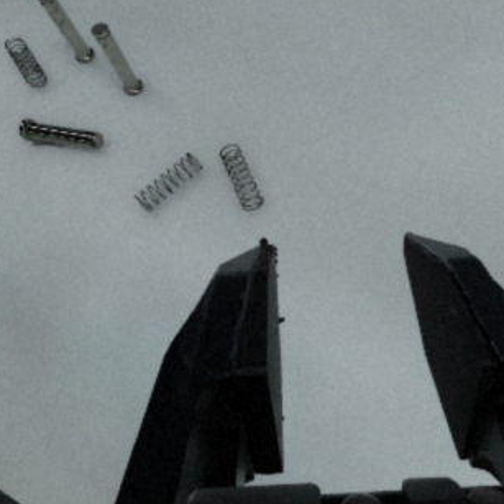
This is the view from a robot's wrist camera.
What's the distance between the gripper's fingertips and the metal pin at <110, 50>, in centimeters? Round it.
27
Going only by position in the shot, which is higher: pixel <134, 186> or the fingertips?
pixel <134, 186>
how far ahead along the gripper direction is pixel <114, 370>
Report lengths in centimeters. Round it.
7
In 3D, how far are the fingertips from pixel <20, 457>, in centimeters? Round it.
24
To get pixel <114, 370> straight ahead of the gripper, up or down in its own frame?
down
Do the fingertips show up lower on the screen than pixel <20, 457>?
no
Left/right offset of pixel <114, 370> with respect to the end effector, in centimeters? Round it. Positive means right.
-12
